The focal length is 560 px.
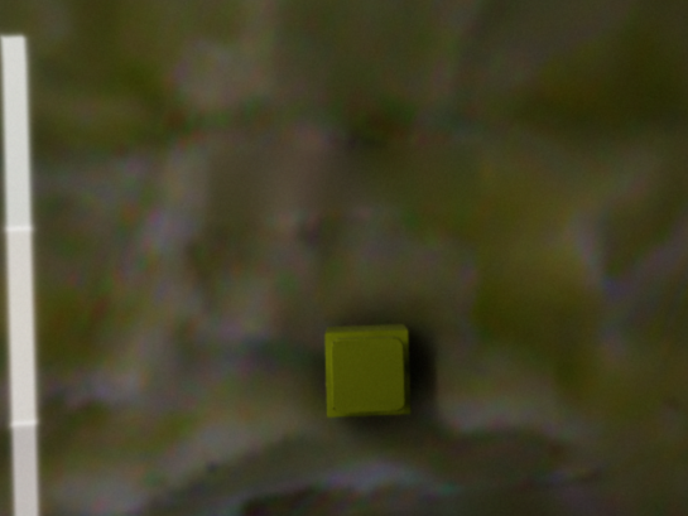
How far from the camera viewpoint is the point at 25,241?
0.117m

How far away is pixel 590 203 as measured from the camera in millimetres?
115

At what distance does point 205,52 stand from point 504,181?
0.068m

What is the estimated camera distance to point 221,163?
0.117 m

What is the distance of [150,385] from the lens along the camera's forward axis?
0.117m

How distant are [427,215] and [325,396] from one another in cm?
4.3

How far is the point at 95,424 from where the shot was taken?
0.384 feet

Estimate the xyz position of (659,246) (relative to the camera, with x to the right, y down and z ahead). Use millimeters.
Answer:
(66, -2, 115)

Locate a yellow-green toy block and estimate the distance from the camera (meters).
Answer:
(357,357), 0.104 meters

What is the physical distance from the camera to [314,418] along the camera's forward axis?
0.116 metres

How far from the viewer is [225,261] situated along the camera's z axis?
0.382 feet

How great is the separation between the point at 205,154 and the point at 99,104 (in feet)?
0.079

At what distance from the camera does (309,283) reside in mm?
116

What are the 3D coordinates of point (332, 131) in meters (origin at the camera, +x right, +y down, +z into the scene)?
(-0.002, -0.026, 0.116)

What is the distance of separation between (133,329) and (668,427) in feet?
0.367
